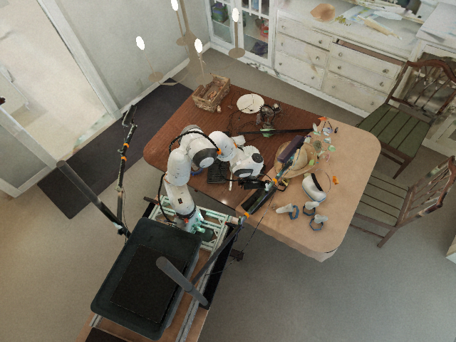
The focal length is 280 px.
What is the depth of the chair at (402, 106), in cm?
236.7
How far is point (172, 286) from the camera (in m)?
1.373
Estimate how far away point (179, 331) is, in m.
1.431
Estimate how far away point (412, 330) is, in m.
2.047
